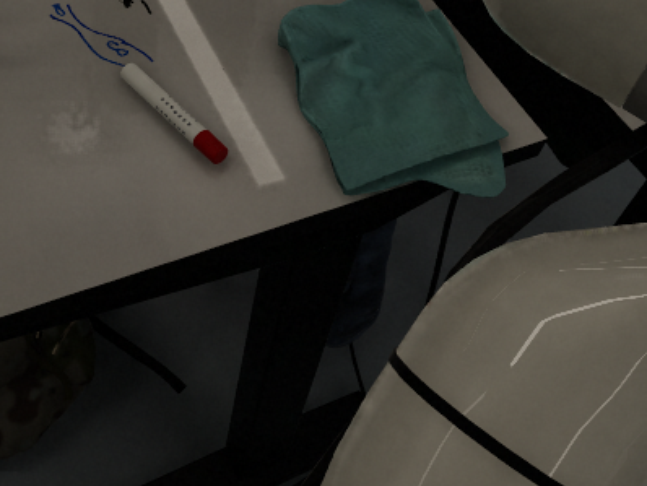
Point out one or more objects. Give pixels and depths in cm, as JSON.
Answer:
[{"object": "white marker pen", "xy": [213, 151], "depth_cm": 73.3}, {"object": "green towel", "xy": [386, 49], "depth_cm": 83.6}]

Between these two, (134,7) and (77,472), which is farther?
(77,472)

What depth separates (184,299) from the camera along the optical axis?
1563mm

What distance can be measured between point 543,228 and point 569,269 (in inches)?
62.33

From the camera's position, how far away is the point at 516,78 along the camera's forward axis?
116.6 cm

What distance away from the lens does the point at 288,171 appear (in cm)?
75.7

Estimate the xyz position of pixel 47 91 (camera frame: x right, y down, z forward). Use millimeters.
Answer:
(-248, -137, 765)

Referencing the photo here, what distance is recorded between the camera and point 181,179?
2.403 feet

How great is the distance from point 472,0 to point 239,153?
383mm

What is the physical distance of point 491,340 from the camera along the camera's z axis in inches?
10.65

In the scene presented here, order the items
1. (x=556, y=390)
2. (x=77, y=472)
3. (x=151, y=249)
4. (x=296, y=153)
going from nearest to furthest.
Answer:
(x=556, y=390)
(x=151, y=249)
(x=296, y=153)
(x=77, y=472)

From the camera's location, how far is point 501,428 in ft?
0.862

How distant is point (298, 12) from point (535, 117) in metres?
0.460

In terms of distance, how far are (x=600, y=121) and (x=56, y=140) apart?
0.558m

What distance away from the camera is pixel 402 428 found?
0.918 feet

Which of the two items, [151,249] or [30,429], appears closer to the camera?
[151,249]

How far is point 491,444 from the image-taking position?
26.2 centimetres

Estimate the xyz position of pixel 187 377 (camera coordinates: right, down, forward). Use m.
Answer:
(-0.231, 0.229, 1.477)
